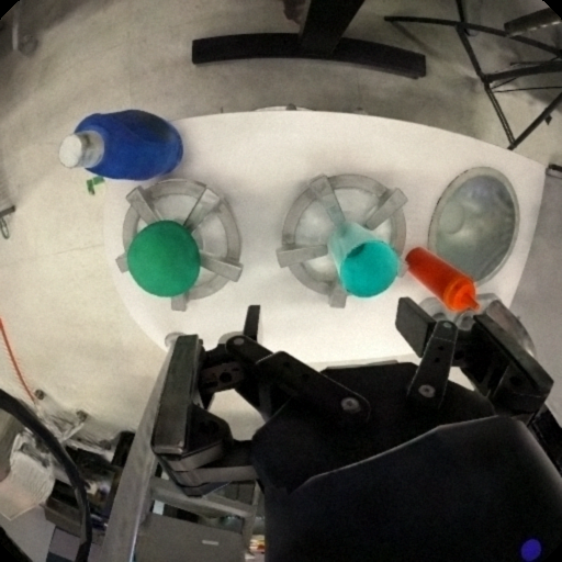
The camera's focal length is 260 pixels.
So how far is the red ketchup bottle at (438, 277) from the sink bowl at (486, 215)?
A: 7.6 inches
B: 4.8 inches
C: 12.1 inches
D: 19.2 inches
=> A
So how far is the teal cup at (364, 262) from the blue bottle at (125, 133)?
A: 53.5 inches
B: 8.8 inches
C: 16.1 inches
D: 29.3 inches
=> B
So how far is the spot at pixel (107, 198) from the spot at pixel (469, 294)?
A: 14.5 inches
B: 9.6 inches
C: 6.3 inches
=> A
So how far is the spot at pixel (256, 146) from the spot at pixel (208, 516)?
A: 38.9 inches
B: 61.2 inches
C: 24.7 inches
=> B
So how far is the spot at pixel (363, 323) from the spot at pixel (105, 239)?
A: 95.4 inches
B: 12.8 inches
C: 48.9 inches
D: 25.1 inches
=> B
